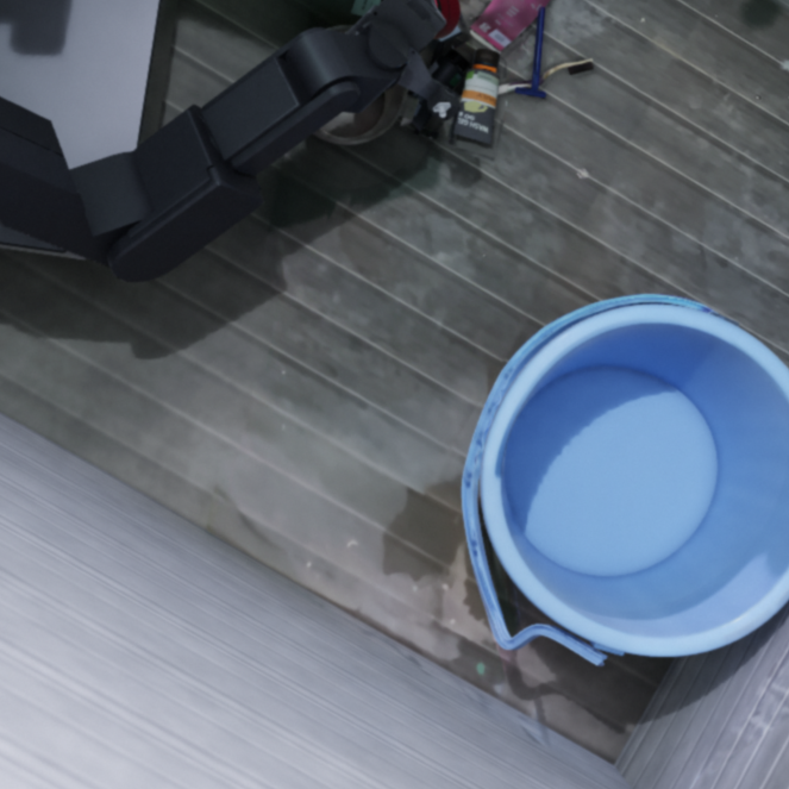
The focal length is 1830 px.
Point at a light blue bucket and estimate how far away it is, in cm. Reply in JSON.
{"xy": [643, 524], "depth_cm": 233.5}
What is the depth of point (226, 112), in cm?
183.5
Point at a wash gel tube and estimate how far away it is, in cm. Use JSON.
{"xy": [476, 121], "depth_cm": 229.5}
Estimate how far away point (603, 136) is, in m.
2.35
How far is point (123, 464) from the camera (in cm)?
225.1
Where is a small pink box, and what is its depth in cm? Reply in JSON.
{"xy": [494, 27], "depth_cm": 232.5}
